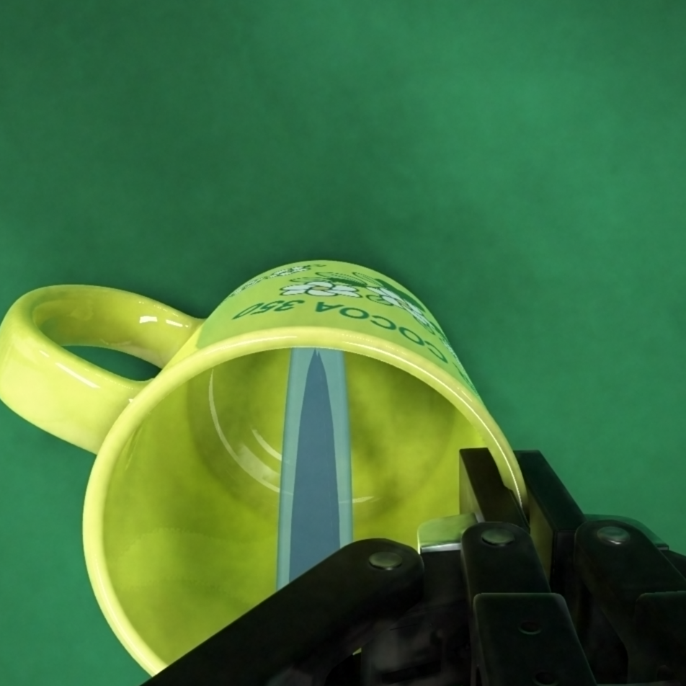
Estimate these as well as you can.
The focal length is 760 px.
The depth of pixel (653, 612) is 9.2 centimeters.
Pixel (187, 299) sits 24.4 centimeters from the camera.
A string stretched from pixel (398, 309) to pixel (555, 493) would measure 5.8 centimeters.
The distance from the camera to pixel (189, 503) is 20.7 centimeters.
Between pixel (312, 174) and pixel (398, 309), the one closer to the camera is pixel (398, 309).
